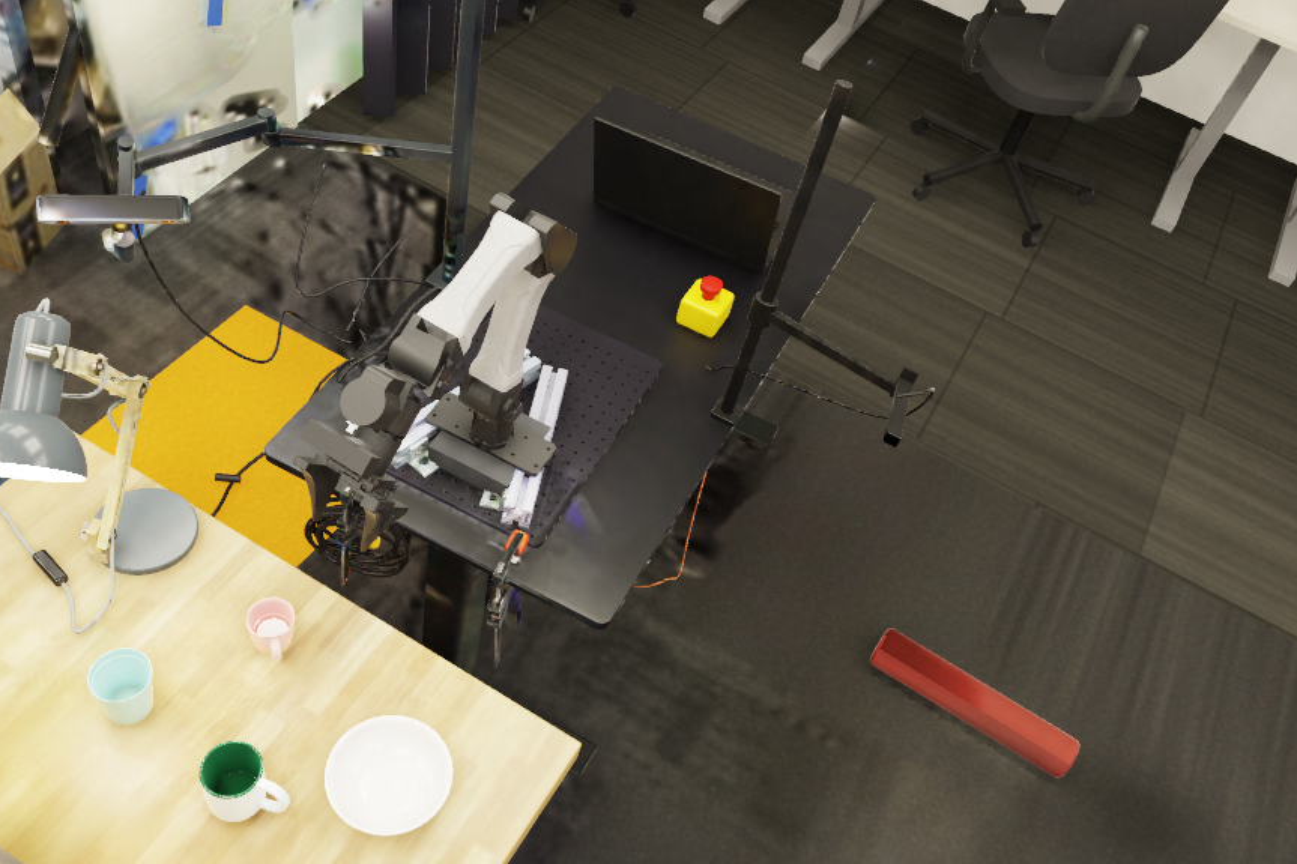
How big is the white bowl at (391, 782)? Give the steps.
Real size ≈ 15.7 cm
Edges: (324, 775), (452, 775)
Size in pixels = 452 - 324 = 128 px
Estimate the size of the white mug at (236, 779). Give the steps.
Real size ≈ 10.0 cm
Edges: (219, 743), (254, 814)
Size in pixels = √((254 - 219)² + (814 - 743)²) = 79 px
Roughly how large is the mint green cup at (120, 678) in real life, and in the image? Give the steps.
Real size ≈ 9.5 cm
Edges: (120, 649), (120, 724)
Size in pixels = 724 - 649 = 75 px
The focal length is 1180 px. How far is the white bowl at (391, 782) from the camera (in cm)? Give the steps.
Depth = focal length × real size / size in pixels = 1180 × 15.7 / 128 = 144.7 cm
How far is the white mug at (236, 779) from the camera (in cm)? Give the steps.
Depth = focal length × real size / size in pixels = 1180 × 10.0 / 79 = 149.4 cm
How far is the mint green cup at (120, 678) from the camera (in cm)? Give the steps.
Depth = focal length × real size / size in pixels = 1180 × 9.5 / 75 = 149.5 cm
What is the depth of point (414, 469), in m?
1.83
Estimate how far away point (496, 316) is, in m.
1.64
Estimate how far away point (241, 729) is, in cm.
152.8
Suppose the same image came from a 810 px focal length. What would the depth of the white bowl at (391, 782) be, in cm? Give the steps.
Depth = focal length × real size / size in pixels = 810 × 15.7 / 128 = 99.4 cm
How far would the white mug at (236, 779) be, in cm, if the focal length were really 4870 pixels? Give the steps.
Depth = focal length × real size / size in pixels = 4870 × 10.0 / 79 = 616.5 cm
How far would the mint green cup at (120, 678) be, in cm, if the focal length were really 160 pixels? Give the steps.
Depth = focal length × real size / size in pixels = 160 × 9.5 / 75 = 20.3 cm
